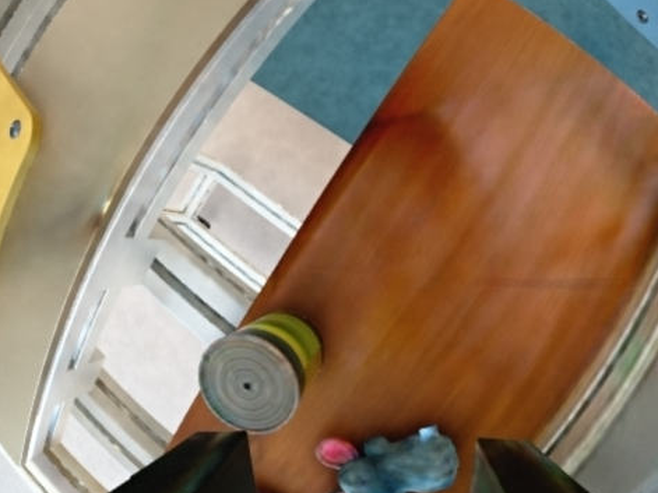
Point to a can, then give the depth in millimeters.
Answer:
[246,386], 144 millimeters

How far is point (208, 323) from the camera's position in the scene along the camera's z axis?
9.03 inches

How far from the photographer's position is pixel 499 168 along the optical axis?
0.181m

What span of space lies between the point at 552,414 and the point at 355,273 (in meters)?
0.138

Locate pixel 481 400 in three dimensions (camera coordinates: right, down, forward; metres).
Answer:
(0.078, 0.084, 0.184)

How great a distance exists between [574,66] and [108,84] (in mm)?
238

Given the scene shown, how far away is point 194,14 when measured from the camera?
0.122m

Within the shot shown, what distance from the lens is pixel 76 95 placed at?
133mm

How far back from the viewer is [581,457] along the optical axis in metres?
0.139

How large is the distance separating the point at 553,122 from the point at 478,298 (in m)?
0.104

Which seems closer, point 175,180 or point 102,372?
point 175,180

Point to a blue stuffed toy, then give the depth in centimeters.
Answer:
(387, 490), 17.0 centimeters

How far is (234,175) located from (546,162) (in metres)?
0.768

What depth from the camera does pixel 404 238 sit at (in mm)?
190

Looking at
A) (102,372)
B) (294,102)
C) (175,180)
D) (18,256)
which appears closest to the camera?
(18,256)

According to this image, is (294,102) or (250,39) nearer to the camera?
(250,39)

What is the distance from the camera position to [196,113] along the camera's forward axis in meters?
0.182

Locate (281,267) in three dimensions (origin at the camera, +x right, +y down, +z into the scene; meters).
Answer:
(-0.025, 0.011, 0.201)

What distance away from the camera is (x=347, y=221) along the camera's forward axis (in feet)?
0.639
